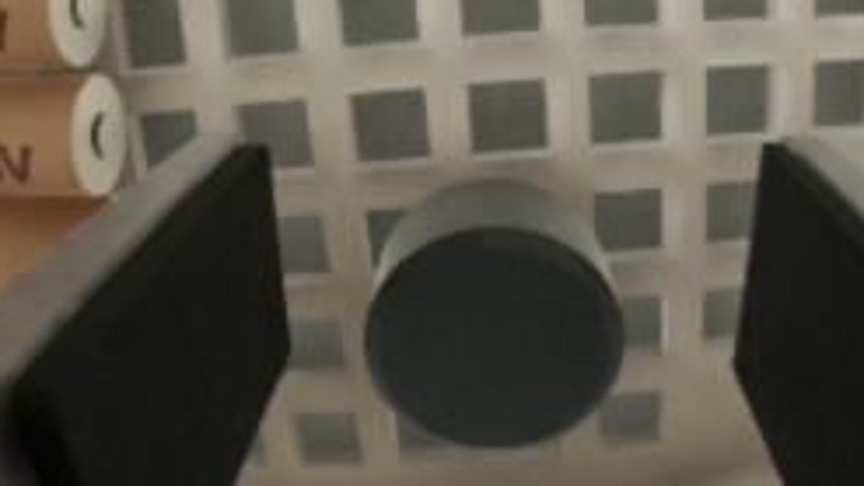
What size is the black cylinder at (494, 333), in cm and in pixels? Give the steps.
Actual span: about 3.1 cm
Opposite edges: (494, 179), (494, 453)
Apparent span = 453 - 179 = 274 px
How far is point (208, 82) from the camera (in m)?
0.090
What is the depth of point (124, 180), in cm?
9.3
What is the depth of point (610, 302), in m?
0.080
